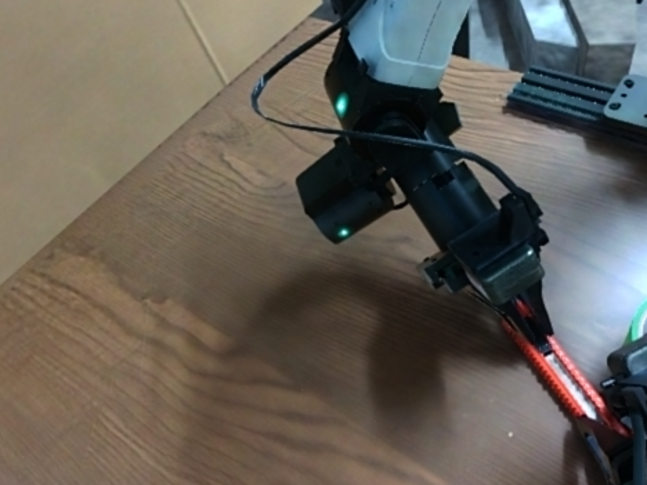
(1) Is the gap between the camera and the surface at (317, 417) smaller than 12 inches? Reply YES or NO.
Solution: NO
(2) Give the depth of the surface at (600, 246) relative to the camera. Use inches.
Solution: about 21.1 inches
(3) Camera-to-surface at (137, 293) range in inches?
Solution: about 24.2 inches
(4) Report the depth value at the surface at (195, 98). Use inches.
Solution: about 29.9 inches
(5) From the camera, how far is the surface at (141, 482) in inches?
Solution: about 19.5 inches
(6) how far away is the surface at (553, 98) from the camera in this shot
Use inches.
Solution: about 24.9 inches
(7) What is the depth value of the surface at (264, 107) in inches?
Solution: about 29.6 inches
